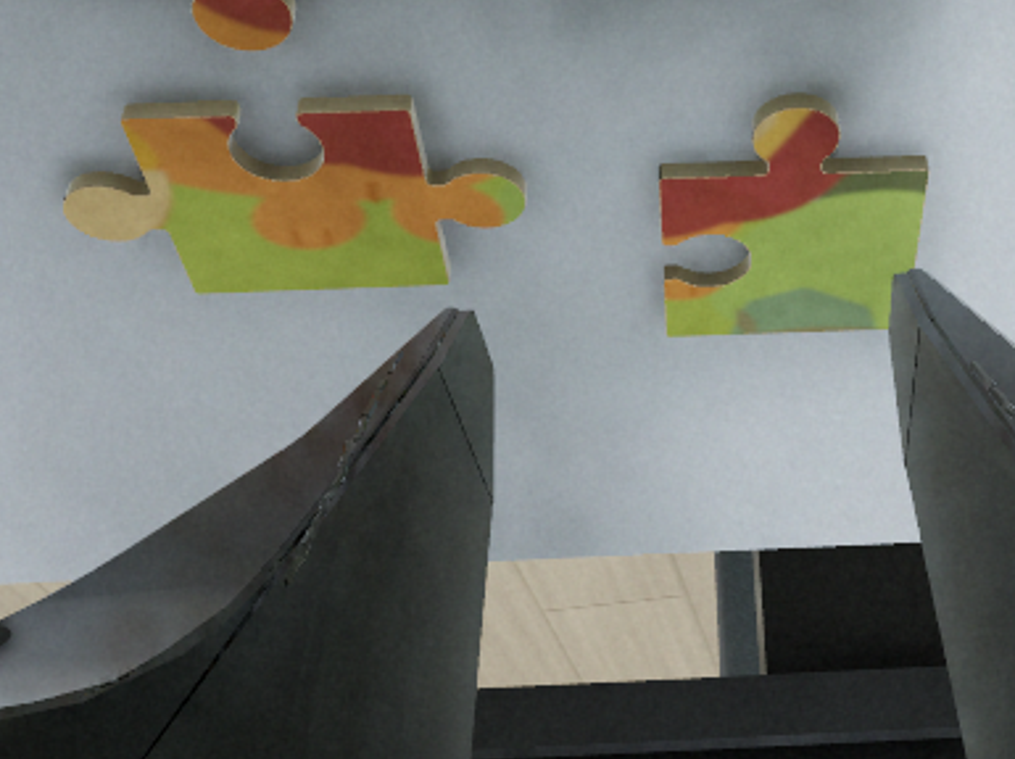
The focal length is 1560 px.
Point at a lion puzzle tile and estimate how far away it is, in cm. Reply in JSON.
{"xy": [367, 167], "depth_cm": 16.7}
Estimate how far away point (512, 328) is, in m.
0.195
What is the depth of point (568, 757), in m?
0.294
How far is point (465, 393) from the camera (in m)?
0.139
